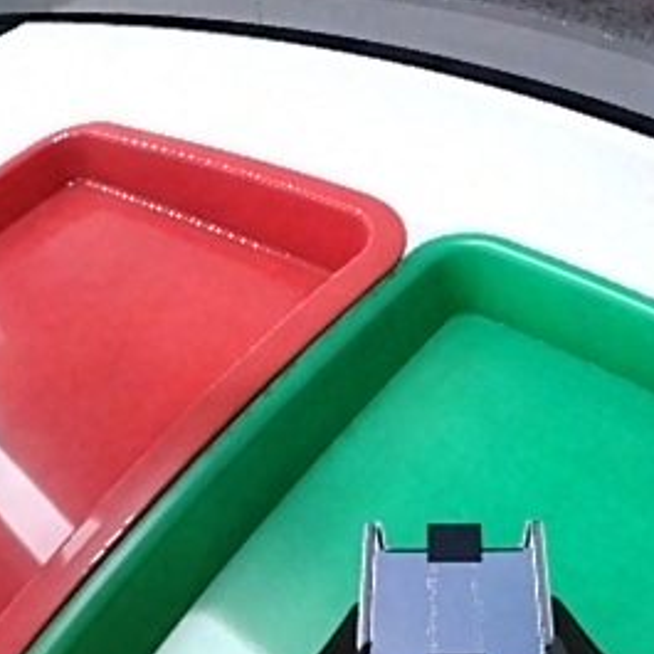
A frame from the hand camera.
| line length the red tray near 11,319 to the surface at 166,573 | 175 mm |
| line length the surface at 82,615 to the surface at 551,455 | 148 mm |
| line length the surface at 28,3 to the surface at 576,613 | 909 mm |
